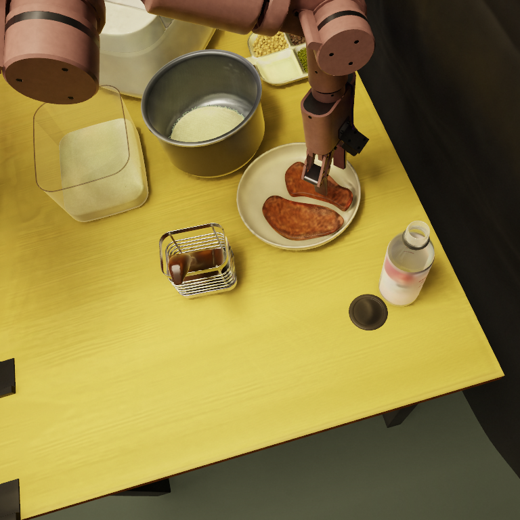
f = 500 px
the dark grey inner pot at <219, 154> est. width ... 19.8 centimeters
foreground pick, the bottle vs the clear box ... The bottle
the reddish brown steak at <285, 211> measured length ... 12.9 centimeters
